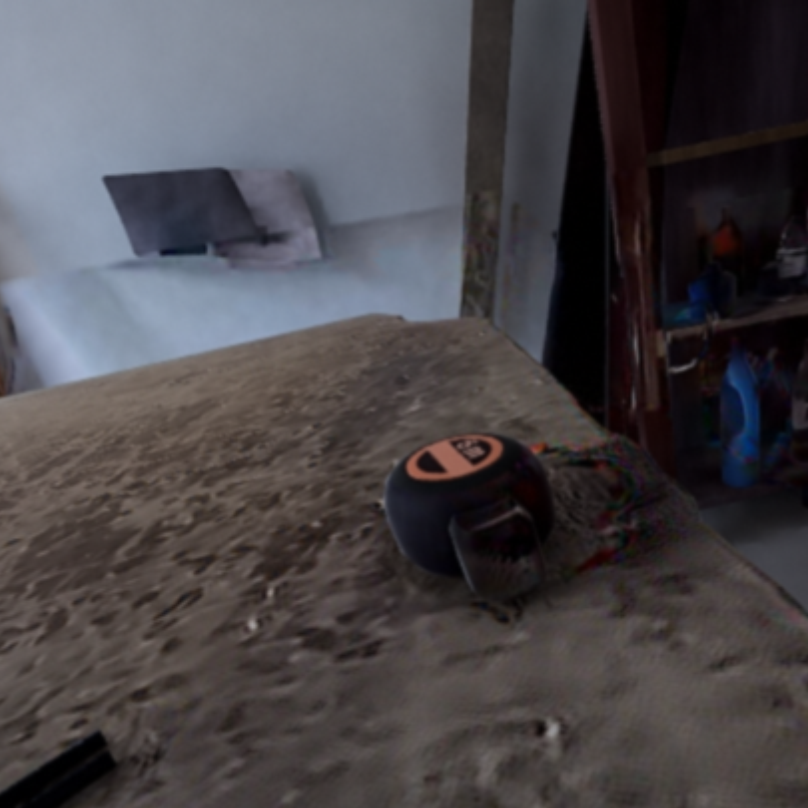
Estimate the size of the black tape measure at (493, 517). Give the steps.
Actual size ≈ 6.5 cm
Edge pixels: (387, 517), (554, 517)
Apparent size = 554 - 387 = 167 px
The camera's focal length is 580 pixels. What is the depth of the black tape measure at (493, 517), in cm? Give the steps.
Distance = focal length · actual size / apparent size = 580 · 6.5 / 167 = 22.6 cm
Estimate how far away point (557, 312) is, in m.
1.449
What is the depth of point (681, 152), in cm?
115.9
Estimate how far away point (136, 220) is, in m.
1.376
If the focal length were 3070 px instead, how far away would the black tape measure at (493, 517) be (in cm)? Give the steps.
Distance = focal length · actual size / apparent size = 3070 · 6.5 / 167 = 119.5 cm
